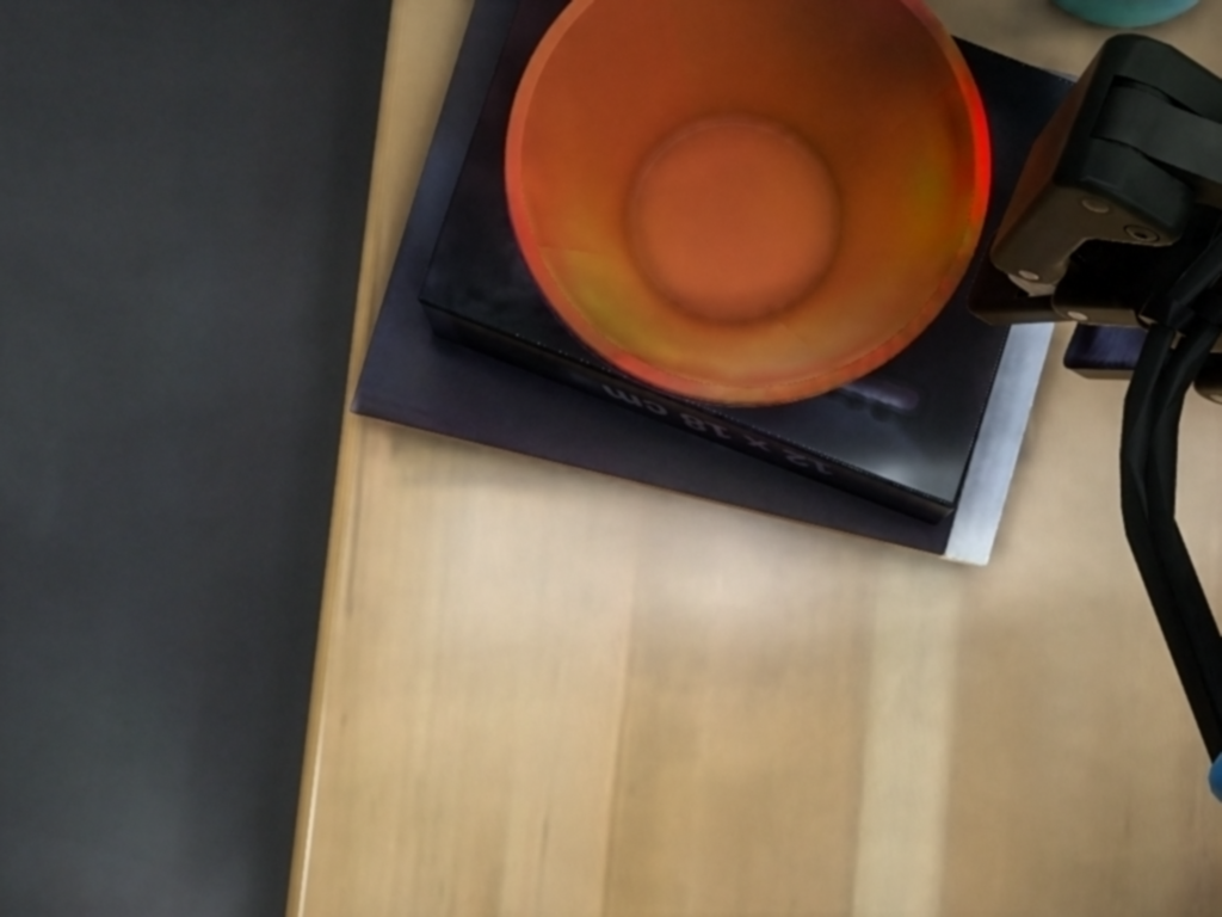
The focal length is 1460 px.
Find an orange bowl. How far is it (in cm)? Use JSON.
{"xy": [846, 186], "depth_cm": 41.2}
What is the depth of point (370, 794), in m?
0.46
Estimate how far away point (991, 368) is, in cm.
42.2
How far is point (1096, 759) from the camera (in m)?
0.46
